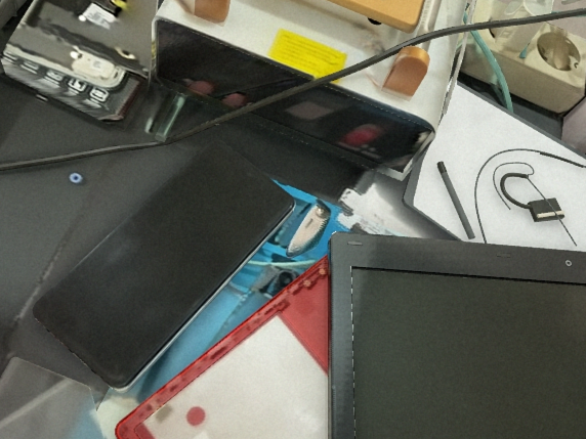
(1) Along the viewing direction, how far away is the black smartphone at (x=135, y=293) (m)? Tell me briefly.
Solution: 0.367 m.
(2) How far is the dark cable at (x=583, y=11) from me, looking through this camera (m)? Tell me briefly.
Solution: Roughly 0.405 m.
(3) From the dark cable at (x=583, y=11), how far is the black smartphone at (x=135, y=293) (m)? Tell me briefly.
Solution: The distance is about 0.348 m.
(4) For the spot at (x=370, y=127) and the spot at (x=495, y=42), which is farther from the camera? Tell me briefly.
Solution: I think the spot at (x=495, y=42).
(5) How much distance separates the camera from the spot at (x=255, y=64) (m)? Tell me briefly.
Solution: Looks like 0.394 m.
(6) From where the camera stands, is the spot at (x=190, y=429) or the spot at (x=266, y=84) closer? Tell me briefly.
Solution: The nearer one is the spot at (x=190, y=429).
